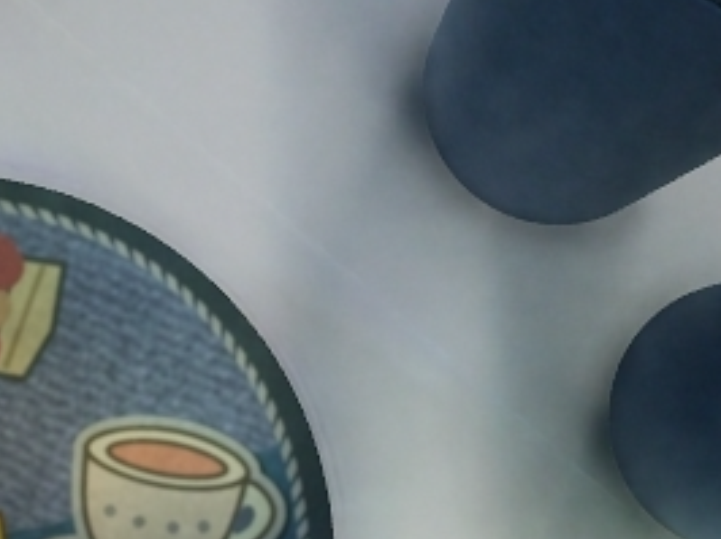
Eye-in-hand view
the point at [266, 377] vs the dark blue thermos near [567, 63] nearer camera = dark blue thermos near [567, 63]
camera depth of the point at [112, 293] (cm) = 36.6
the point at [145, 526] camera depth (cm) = 36.1
